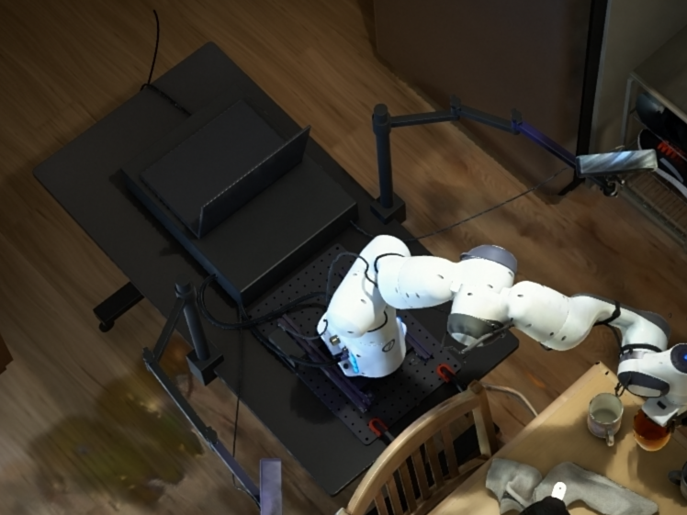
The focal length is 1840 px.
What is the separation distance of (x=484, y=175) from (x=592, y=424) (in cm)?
144.6

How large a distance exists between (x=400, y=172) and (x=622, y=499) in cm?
167.1

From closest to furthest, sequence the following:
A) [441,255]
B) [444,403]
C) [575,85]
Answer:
[444,403]
[575,85]
[441,255]

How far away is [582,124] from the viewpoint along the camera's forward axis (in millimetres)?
5141

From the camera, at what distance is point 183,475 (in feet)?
16.833

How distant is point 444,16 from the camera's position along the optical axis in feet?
16.656

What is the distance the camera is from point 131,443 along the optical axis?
5.185 m

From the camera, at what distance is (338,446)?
14.118 feet

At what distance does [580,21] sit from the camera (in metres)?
4.613

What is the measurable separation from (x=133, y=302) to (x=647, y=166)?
1.872 meters

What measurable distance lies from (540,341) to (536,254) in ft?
5.267

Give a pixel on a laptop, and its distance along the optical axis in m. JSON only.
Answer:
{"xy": [185, 180], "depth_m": 4.547}

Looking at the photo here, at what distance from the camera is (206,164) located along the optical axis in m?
4.565

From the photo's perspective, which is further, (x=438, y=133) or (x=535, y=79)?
(x=438, y=133)

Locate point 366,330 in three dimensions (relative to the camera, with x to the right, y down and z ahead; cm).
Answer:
(4.9, 15.8, 401.0)

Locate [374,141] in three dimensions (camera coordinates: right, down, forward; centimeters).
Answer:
(9.4, -35.3, 561.1)

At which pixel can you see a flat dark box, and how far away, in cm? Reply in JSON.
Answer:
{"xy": [243, 265], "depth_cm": 444.4}

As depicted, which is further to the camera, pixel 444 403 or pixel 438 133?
pixel 438 133

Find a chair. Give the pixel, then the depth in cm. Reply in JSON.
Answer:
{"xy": [486, 434], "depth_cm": 439.2}

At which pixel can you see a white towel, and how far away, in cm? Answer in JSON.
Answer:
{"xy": [602, 493], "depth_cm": 419.8}

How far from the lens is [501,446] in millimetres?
5118
